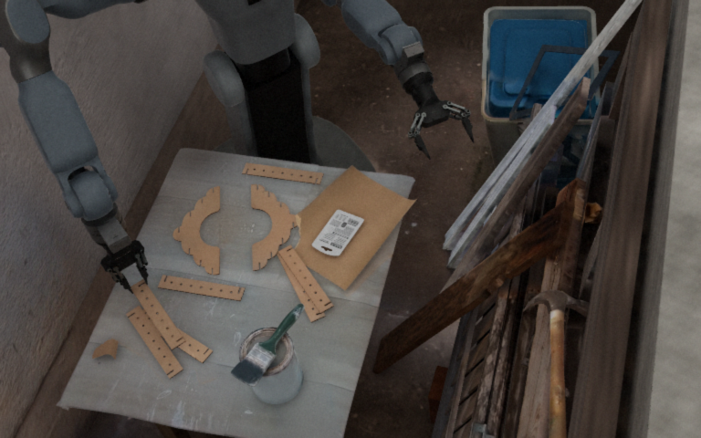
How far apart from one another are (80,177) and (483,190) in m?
1.269

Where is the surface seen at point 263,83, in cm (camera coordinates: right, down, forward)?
(-21.5, -33.4, 227.3)

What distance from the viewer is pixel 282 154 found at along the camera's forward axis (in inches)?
101.73

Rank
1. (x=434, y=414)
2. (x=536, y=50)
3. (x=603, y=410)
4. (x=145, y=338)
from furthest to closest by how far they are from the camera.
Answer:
1. (x=536, y=50)
2. (x=434, y=414)
3. (x=145, y=338)
4. (x=603, y=410)

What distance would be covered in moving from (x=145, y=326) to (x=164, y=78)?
99.0 cm

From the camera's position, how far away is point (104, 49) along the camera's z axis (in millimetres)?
2402

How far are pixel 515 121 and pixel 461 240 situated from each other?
392mm

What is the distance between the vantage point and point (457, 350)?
245.6cm

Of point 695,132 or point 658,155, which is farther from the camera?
point 658,155

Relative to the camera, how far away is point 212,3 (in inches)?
78.66

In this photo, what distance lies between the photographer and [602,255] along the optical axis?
1.610 m

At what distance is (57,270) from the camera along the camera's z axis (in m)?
2.362

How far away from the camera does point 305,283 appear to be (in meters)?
2.036

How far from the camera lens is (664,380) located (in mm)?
1177

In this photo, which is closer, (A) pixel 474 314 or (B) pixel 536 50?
(A) pixel 474 314

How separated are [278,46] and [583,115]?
1048 mm

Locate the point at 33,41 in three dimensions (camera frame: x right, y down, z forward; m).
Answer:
(-0.576, -0.322, 1.675)

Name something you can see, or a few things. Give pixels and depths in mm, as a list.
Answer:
- long white moulding board (612,27): 2014 mm
- large tan paper sheet (356,255): 2069 mm
- green handled paint brush (248,366): 1768 mm
- holed strip (154,349): 1978 mm
